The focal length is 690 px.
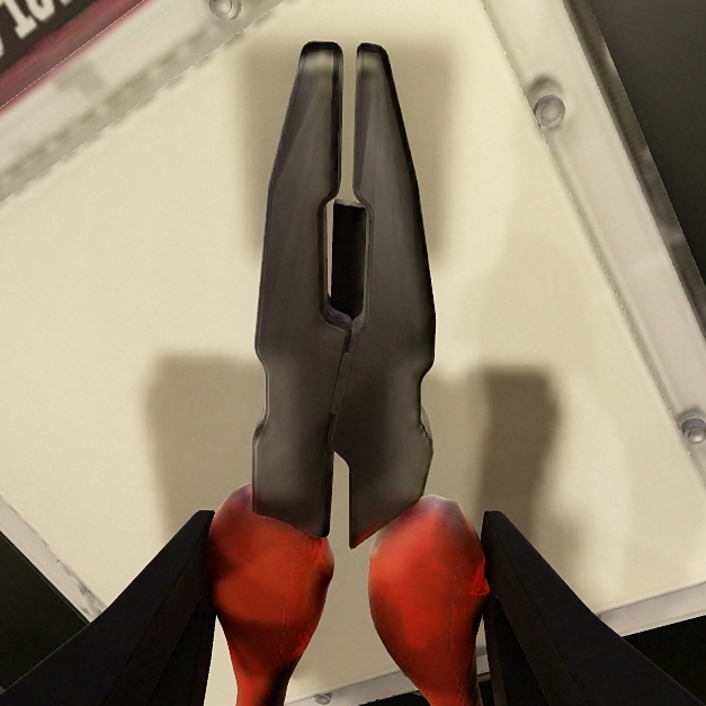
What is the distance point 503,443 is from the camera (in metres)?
0.178

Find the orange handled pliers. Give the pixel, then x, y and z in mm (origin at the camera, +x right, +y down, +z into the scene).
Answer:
[425,614], at (12, 43, 114)

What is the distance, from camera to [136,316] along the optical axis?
17.3 cm

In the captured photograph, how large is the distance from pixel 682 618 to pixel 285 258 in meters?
0.180

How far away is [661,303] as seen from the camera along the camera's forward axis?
159 mm

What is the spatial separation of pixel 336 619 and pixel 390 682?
0.037m

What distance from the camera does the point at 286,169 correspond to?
0.092 meters

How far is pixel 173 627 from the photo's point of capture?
0.097m

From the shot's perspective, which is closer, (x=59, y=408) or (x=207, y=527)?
(x=207, y=527)

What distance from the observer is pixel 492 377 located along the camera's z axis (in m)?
0.169

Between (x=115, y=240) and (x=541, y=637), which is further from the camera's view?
(x=115, y=240)

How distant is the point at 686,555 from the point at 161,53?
182mm

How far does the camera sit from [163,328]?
0.174 metres

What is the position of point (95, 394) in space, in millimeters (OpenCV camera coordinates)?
(-70, 11, 186)

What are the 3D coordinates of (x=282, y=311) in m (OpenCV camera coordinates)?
(-0.010, -0.006, 0.099)

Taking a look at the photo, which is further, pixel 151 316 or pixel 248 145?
pixel 151 316

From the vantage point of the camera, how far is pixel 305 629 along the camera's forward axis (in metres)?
0.117
